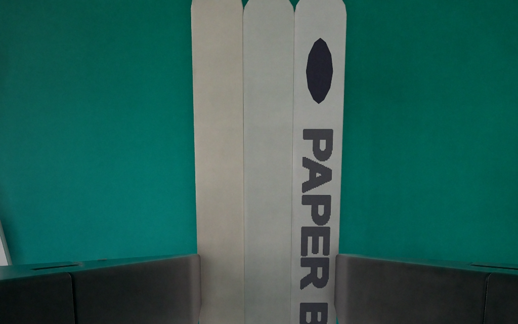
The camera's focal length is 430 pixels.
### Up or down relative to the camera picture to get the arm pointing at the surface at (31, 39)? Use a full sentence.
For pointing at the surface at (31, 39), the required shift in the wrist image is up.

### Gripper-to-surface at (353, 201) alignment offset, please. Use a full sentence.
In its own frame, the gripper should go toward the surface at (353, 201) by 2.6 cm right and 0.5 cm up.

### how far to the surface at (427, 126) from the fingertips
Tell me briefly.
Distance from the fingertips to the surface at (427, 126): 6.5 cm.

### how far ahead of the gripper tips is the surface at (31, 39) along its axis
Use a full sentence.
Ignoring sideways offset, the surface at (31, 39) is ahead of the fingertips along the gripper's axis by 3.5 cm.

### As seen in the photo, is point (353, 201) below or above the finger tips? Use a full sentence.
Point (353, 201) appears above the finger tips in the photo.

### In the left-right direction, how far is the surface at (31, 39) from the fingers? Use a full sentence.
With respect to the gripper tips, the lateral displacement of the surface at (31, 39) is 6.5 cm left.

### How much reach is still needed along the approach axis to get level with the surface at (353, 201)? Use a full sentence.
The approach-axis offset between the TCP and the surface at (353, 201) is 3.9 cm.

